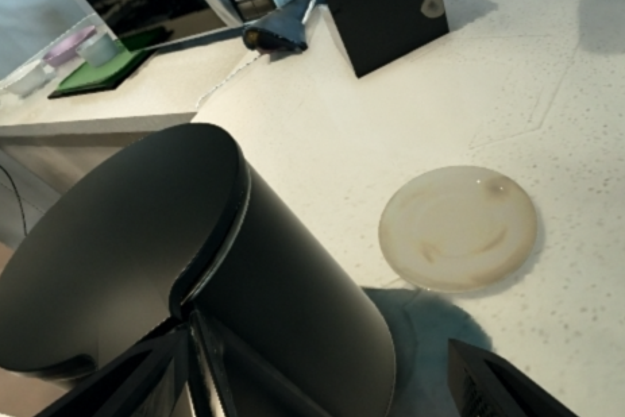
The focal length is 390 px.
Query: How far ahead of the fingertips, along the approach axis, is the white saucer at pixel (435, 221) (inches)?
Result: around 9.1 in
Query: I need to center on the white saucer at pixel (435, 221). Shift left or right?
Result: right
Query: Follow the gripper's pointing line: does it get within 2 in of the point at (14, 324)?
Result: no
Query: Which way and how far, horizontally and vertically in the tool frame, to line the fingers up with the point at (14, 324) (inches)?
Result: left 4.1 in, down 0.9 in
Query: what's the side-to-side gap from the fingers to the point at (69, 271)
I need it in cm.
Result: left 8.9 cm
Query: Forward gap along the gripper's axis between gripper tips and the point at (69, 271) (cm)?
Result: around 6.4 cm
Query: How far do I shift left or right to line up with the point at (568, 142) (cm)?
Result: right 20.2 cm
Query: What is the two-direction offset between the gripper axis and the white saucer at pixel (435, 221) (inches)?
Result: right 3.6 in, down 1.3 in
